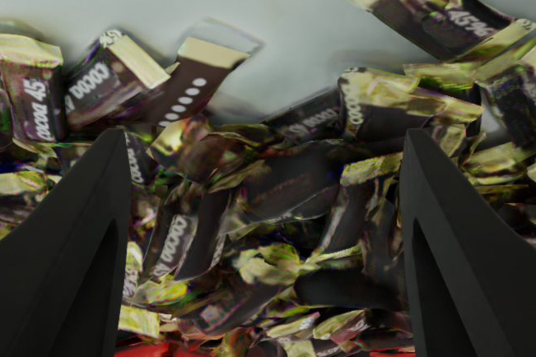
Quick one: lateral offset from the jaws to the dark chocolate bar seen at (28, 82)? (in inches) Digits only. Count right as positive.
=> -3.3
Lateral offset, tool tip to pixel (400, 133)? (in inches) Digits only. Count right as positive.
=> +1.9
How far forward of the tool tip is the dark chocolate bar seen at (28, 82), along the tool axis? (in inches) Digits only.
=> 5.0
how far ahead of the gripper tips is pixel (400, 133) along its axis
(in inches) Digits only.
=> 4.8
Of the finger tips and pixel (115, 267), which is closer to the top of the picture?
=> the finger tips
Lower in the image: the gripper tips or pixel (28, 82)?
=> the gripper tips
